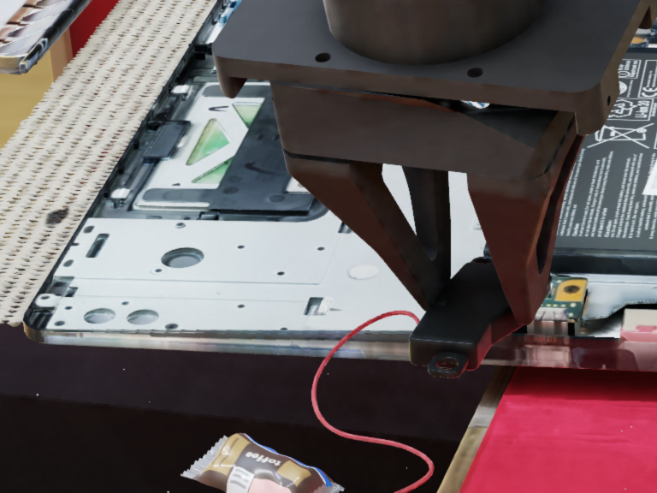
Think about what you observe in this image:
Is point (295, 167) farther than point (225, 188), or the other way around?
point (225, 188)

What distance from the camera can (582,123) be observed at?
1.986ft

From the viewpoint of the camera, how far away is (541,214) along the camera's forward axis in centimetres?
63.4

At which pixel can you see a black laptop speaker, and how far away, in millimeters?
[454, 335], 681 millimeters

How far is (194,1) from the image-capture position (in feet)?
3.469

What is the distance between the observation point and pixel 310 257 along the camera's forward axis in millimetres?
834

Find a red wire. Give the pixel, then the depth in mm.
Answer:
(354,436), 646 mm

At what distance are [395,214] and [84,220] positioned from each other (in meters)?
0.225

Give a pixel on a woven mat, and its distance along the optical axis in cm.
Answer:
(172, 23), 103.7 cm

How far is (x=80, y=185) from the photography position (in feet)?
2.986

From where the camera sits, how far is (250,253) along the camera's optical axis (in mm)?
840

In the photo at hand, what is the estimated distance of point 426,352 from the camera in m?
0.681

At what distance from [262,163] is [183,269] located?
8.0 centimetres

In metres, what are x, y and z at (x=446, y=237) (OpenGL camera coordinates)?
(0.033, 0.002, -0.704)

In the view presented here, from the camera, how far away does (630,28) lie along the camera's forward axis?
62.0 centimetres

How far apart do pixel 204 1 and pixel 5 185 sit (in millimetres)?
175

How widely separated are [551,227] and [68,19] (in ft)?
1.236

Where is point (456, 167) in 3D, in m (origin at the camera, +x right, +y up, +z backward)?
(0.032, 0.020, -0.628)

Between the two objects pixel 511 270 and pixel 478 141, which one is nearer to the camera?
pixel 478 141

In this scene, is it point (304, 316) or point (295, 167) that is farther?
point (304, 316)
